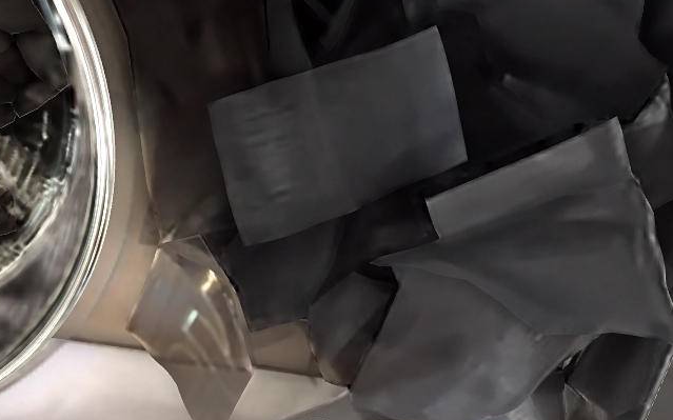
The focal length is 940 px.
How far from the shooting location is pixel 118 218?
32.0cm

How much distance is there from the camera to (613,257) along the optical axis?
24.2 cm

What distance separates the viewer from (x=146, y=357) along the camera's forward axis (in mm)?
343

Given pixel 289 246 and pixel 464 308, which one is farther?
pixel 289 246

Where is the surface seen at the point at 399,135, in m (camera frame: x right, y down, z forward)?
(0.017, -0.020, 0.253)

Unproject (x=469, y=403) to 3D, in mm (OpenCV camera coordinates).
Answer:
(42, 61, 293)

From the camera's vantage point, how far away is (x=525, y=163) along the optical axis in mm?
237

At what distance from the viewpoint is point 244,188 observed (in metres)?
0.26

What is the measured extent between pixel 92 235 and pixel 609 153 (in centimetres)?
14.3

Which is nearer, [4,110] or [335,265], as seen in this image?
[4,110]

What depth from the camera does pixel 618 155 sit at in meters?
0.23

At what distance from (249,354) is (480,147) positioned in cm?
11.7

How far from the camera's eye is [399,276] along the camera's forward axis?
272mm

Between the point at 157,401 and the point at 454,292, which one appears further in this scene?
the point at 157,401

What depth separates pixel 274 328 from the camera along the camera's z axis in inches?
13.40

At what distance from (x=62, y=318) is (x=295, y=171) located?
0.281ft

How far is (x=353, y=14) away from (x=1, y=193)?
129mm
